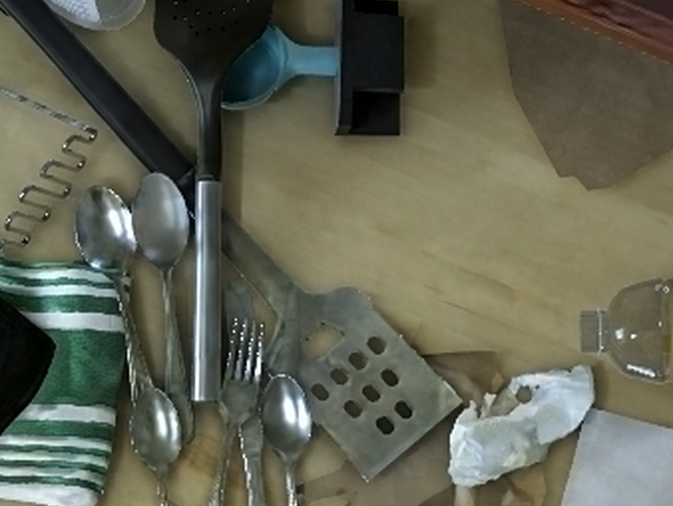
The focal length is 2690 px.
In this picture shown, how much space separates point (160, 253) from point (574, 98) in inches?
12.45

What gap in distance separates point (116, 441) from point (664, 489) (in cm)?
38.0

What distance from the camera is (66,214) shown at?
1.91 metres

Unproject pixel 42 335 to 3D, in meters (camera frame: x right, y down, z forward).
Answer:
(-0.202, 0.057, 1.860)

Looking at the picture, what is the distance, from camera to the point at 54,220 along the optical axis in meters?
1.91

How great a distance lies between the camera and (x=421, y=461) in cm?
185.3

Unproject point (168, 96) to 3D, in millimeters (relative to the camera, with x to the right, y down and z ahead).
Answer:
(-121, -112, 1938)

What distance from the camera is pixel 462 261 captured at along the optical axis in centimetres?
189.7

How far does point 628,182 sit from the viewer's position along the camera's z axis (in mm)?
1912

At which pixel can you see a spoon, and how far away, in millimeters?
(293, 439), 1860 millimeters

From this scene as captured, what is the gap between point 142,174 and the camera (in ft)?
6.30

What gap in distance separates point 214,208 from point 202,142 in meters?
0.05

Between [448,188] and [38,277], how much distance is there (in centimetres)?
29.6

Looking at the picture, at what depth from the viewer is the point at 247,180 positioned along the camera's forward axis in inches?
75.52

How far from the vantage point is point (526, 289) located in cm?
189.0
